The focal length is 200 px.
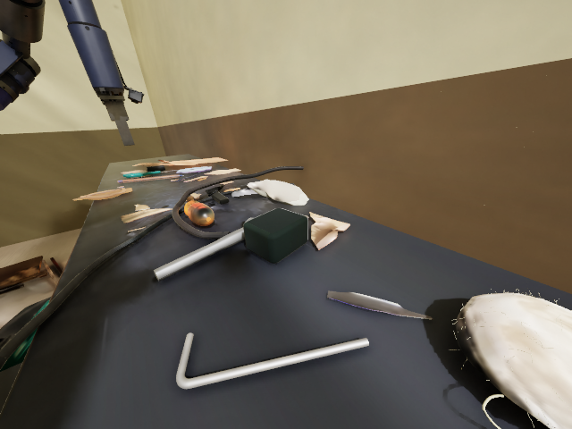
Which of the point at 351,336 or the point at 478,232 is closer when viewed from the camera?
the point at 351,336

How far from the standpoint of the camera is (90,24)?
0.354 metres

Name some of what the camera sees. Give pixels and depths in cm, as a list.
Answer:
- dark block (273, 228): 18.8 cm
- silver metal rod (161, 273): 17.4 cm
- white cotton wad (506, 355): 8.5 cm
- white crumpled wad (284, 193): 33.8 cm
- thick curved hose (219, 180): 37.6 cm

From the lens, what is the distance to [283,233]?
18.4cm

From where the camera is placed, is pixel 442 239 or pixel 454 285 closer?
pixel 454 285

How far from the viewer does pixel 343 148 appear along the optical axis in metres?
0.368

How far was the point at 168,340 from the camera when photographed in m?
0.127

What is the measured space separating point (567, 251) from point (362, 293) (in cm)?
22.1

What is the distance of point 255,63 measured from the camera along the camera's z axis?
511 millimetres

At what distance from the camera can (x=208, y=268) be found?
19.0 cm

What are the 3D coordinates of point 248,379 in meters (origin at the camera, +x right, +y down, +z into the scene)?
(-0.020, 0.088, 0.106)

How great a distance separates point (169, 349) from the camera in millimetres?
122

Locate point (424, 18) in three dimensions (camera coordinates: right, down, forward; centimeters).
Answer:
(16.0, -22.6, 22.9)

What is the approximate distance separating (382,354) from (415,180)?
25.2cm

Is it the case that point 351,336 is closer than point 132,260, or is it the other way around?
point 351,336

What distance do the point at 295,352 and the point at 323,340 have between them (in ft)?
0.060

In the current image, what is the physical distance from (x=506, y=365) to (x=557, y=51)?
258 mm

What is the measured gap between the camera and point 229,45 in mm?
587
